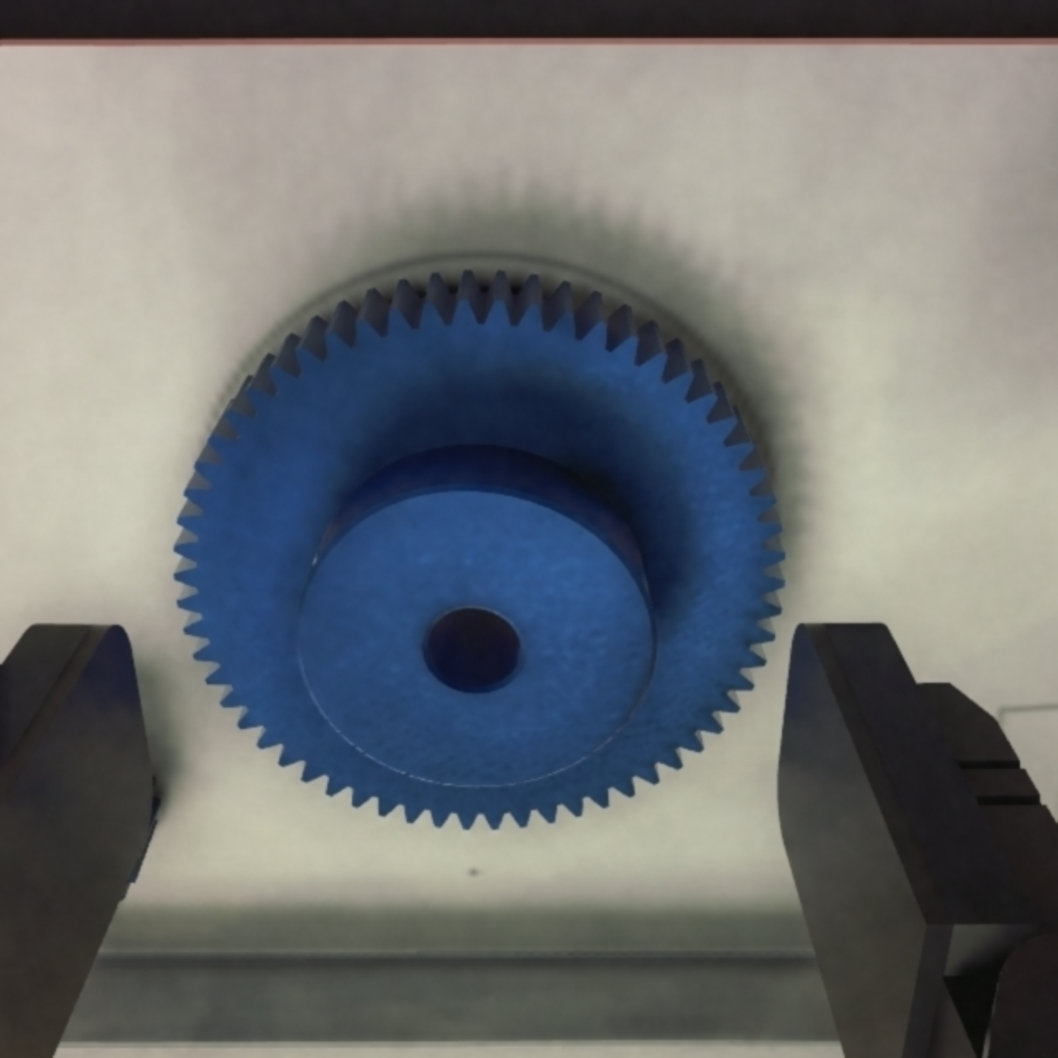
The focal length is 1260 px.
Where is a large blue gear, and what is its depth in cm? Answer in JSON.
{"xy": [473, 528], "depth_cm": 11.4}
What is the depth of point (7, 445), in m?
0.132
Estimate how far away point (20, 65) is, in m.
0.115
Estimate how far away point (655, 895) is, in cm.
16.0
